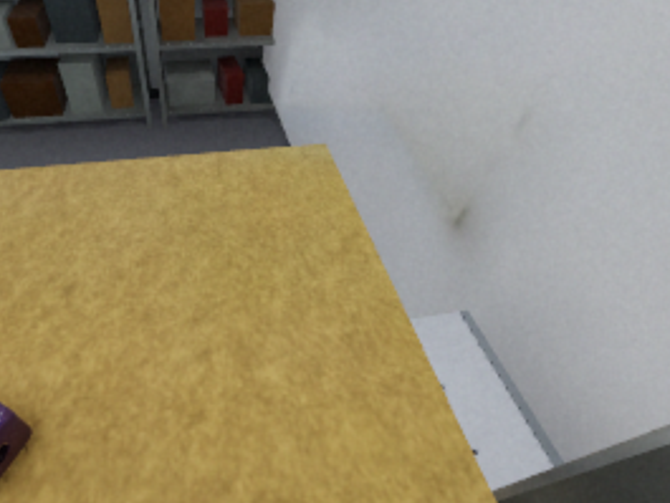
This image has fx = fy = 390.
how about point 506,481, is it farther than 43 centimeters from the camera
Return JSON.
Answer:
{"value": true}
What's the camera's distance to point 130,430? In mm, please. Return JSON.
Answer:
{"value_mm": 198}
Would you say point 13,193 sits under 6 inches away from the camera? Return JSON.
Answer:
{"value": false}
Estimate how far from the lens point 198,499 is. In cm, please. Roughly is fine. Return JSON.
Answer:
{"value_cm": 19}
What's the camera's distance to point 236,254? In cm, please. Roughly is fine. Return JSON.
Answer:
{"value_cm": 29}
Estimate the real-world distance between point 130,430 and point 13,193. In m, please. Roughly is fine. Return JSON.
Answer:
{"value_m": 0.23}
